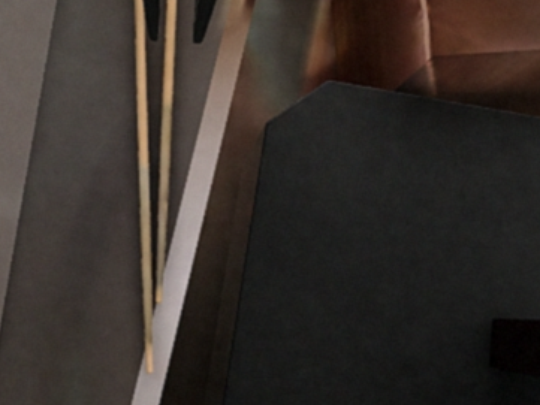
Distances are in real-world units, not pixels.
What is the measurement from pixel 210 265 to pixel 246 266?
0.25 m

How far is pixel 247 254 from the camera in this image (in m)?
0.75

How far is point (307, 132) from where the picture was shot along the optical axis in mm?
779

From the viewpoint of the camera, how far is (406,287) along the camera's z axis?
0.77m

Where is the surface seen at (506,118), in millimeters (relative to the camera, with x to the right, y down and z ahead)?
(258, -96, 819)

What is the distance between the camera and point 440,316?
0.77 meters

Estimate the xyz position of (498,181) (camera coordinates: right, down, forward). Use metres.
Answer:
(0.244, -0.025, 0.806)

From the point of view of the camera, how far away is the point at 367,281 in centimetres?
76.3

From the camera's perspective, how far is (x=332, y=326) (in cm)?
75.0

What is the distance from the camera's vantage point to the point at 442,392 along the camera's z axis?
758 mm

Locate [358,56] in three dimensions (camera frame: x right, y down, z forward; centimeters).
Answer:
(11.8, -20.2, 96.5)

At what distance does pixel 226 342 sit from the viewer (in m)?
0.78

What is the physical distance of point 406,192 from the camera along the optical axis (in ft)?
2.58

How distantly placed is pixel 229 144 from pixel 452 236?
366 millimetres
